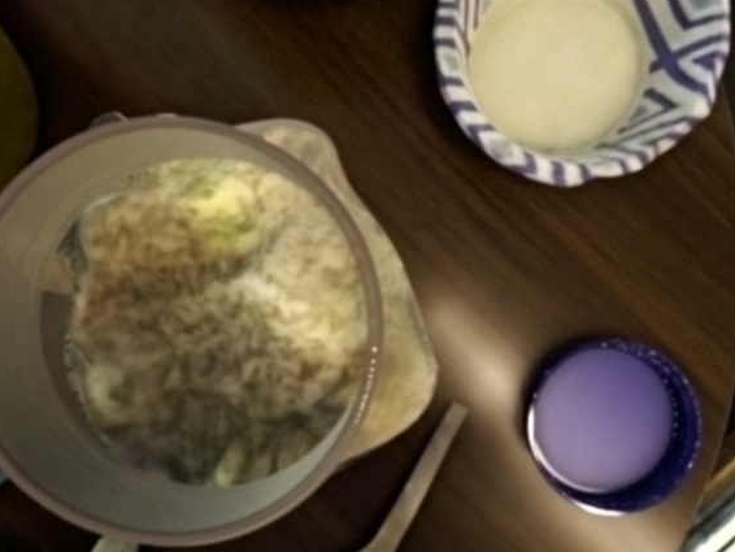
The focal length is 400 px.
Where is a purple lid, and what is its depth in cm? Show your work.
Pixel: (592, 403)
Endpoints: (573, 344), (654, 506)
Size in the image = sqrt((654 - 573)**2 + (506 - 344)**2) = 181 px
True size ~ 9.7 cm
Depth = focal length * true size / size in the image = 400 * 9.7 / 181 = 21.4 cm
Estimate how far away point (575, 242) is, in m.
0.234
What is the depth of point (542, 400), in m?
0.230
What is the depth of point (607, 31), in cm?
23.4
